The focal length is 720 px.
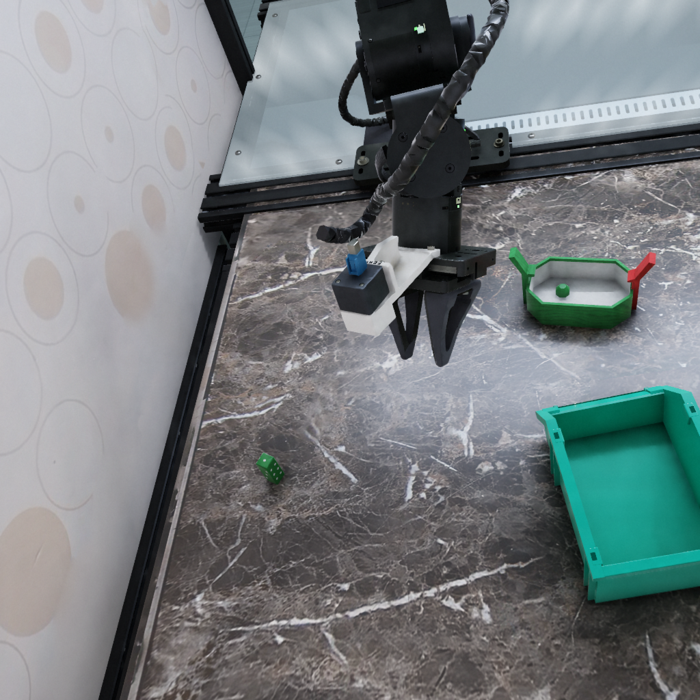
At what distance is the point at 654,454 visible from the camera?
25.52 inches

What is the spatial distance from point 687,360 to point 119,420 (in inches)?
22.91

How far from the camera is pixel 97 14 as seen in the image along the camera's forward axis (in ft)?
2.611

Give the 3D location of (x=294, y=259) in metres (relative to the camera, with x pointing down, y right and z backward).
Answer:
(-0.114, -0.069, -0.909)

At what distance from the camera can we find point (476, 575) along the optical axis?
624 mm

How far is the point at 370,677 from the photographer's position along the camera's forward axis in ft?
1.952

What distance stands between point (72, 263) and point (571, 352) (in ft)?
1.665

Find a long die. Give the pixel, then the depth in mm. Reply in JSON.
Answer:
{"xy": [274, 474], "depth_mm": 710}

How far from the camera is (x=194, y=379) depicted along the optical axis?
2.983 ft

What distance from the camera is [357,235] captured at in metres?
0.534

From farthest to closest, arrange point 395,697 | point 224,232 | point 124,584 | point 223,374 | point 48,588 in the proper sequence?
point 224,232 → point 223,374 → point 124,584 → point 48,588 → point 395,697

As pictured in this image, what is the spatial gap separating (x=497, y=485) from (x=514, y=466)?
0.025 metres

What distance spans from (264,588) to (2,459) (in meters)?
0.253

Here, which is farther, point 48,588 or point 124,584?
point 124,584

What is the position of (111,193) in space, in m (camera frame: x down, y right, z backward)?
(-0.172, -0.263, -0.798)

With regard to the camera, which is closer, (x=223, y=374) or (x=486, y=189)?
(x=223, y=374)

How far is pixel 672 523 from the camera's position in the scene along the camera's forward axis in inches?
23.97

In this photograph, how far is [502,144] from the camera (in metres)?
0.906
